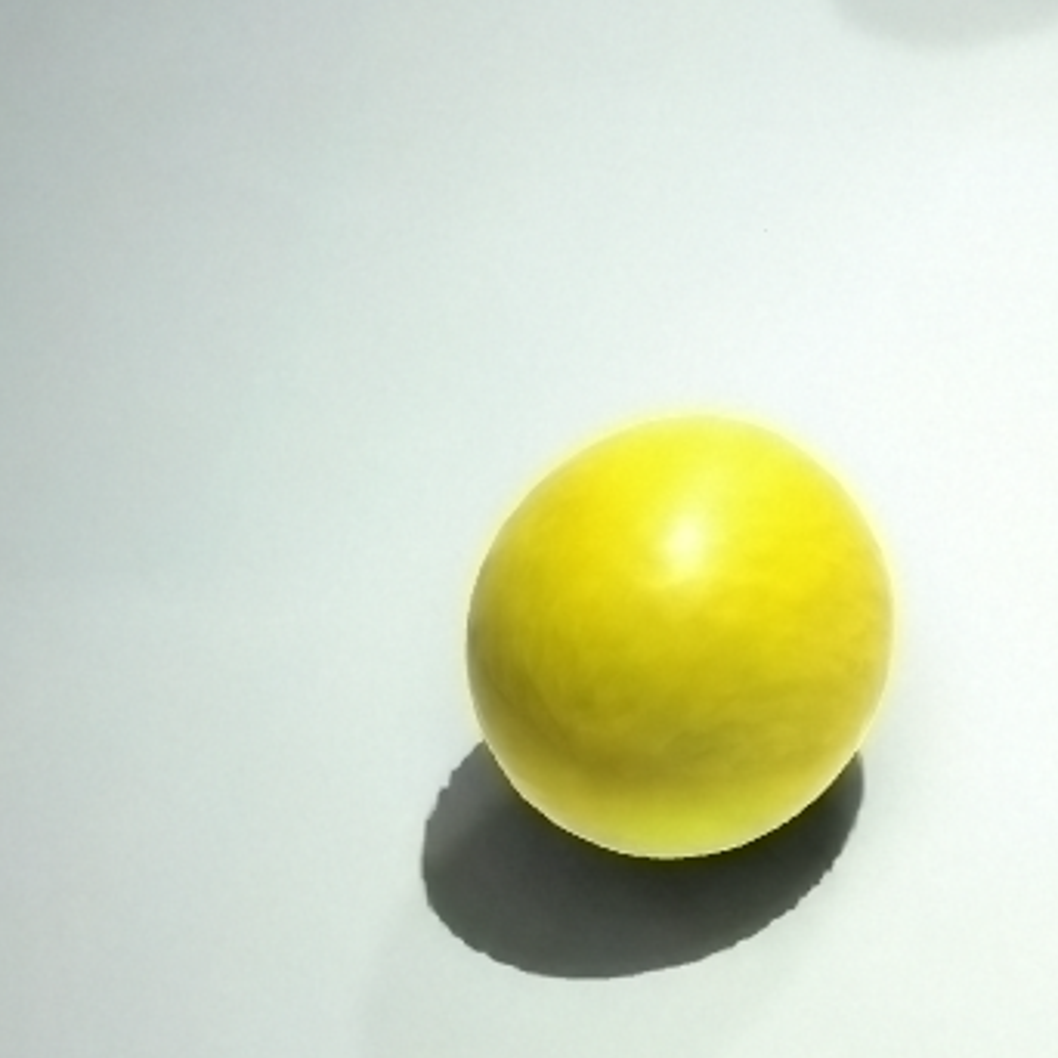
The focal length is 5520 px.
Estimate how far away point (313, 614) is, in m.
0.766
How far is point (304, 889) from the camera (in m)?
0.722
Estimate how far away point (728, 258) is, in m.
0.824
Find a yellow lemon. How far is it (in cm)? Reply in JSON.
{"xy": [744, 592], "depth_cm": 68.6}
